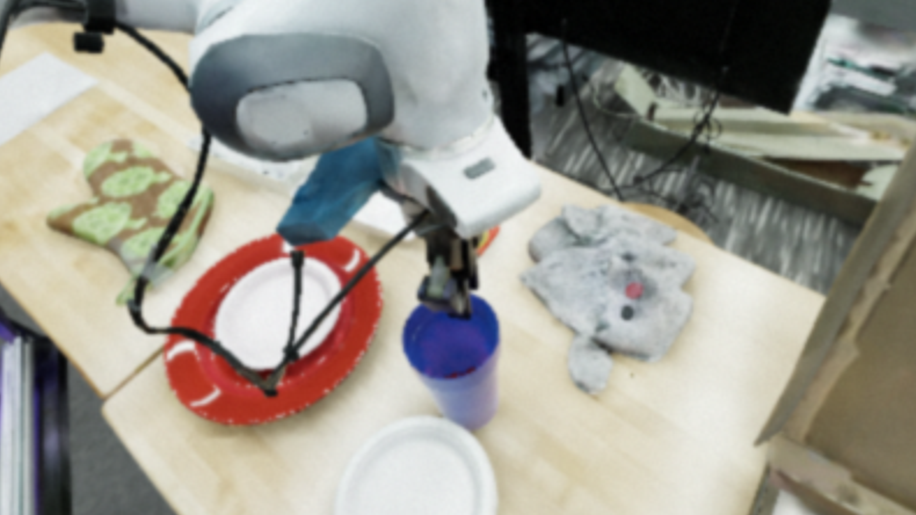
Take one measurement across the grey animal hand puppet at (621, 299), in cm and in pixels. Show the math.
Actual size: about 21.8 cm
Edge pixels: (570, 204), (655, 361)
Size in pixels = sqrt((655 - 570)^2 + (361 - 204)^2) = 179 px
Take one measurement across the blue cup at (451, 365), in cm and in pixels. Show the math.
Actual size: about 7.7 cm
Edge pixels: (415, 374), (500, 355)
Size in pixels = sqrt((500 - 415)^2 + (374 - 355)^2) = 87 px
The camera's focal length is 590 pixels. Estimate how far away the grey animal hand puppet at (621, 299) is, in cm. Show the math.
Distance = focal length * actual size / size in pixels = 590 * 21.8 / 179 = 71.9 cm
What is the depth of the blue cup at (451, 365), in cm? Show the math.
Distance = focal length * actual size / size in pixels = 590 * 7.7 / 87 = 52.2 cm
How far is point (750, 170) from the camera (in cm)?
193.8
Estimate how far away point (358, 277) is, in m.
0.390
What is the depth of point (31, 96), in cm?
111.0
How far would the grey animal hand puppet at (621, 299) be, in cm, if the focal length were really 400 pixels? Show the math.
Distance = focal length * actual size / size in pixels = 400 * 21.8 / 179 = 48.7 cm
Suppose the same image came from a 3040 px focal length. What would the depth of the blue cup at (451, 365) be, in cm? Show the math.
Distance = focal length * actual size / size in pixels = 3040 * 7.7 / 87 = 269.1 cm
